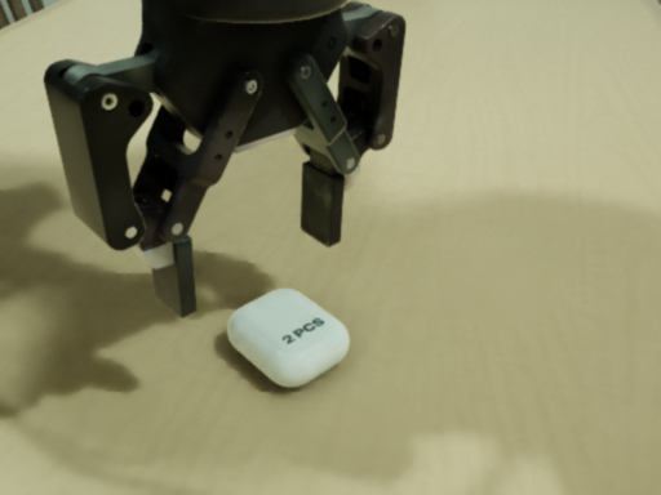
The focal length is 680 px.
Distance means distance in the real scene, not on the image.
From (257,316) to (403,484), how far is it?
3.97 inches

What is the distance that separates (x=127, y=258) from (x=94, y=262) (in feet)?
0.059

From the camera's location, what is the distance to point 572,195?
460 mm

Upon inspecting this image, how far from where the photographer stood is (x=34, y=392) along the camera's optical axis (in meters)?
0.304

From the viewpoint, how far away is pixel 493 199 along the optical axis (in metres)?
0.454

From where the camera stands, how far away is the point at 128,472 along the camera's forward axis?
0.270 metres

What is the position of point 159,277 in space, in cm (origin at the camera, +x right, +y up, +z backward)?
(-6.9, -1.2, -27.4)

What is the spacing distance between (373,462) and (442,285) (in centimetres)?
12.7

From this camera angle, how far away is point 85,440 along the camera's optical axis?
0.283 m

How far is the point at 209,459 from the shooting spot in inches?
10.84

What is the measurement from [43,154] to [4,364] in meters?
0.227

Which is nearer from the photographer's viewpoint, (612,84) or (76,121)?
(76,121)

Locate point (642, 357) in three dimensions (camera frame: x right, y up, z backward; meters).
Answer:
(0.151, -0.053, -0.329)

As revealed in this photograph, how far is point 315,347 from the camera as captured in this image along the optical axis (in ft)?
0.994

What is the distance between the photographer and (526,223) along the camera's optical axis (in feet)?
1.408

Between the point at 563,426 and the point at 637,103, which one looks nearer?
the point at 563,426

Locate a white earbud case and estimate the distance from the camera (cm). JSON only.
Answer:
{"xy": [262, 331], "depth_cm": 30.9}

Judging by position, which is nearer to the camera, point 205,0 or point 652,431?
point 205,0
